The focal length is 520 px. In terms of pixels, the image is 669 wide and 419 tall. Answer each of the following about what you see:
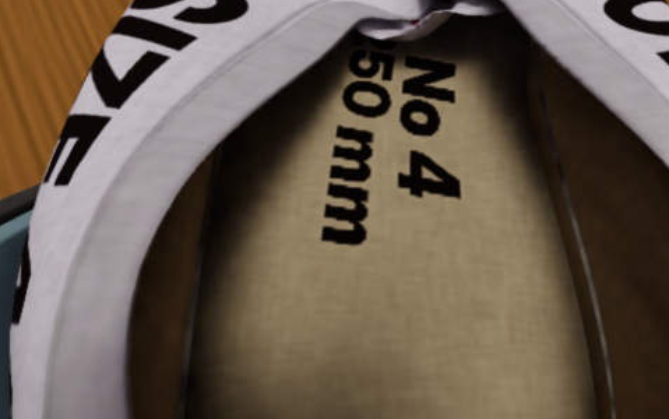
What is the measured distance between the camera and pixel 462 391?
0.073 m

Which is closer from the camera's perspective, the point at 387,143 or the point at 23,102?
the point at 387,143

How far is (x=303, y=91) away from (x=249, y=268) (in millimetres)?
35

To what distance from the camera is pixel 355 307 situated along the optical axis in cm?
8.0

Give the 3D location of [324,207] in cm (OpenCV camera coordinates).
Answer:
(-0.1, 0.0, 8.8)

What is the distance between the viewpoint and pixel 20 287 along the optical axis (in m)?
0.049

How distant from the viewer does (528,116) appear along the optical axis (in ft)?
0.293

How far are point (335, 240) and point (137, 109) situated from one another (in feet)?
0.120

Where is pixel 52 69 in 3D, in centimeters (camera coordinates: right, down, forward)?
(-6.7, -3.4, 13.5)

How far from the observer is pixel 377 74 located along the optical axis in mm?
98

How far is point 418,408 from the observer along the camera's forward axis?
73mm

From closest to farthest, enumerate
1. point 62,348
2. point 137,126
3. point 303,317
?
point 62,348 < point 137,126 < point 303,317

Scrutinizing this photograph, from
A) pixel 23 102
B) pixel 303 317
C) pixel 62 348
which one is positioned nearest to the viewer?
pixel 62 348

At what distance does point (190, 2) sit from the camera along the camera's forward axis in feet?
0.233

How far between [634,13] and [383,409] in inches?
2.55

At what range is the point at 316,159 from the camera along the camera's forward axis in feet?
0.300

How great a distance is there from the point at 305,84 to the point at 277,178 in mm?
20

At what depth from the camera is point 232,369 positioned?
7.8 centimetres

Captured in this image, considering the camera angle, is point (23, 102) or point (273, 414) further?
point (23, 102)

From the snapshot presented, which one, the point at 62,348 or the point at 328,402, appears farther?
the point at 328,402

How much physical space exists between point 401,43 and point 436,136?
0.022 m

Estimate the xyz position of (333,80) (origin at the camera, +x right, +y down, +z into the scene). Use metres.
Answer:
(0.000, -0.025, 0.098)

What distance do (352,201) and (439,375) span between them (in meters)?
0.031
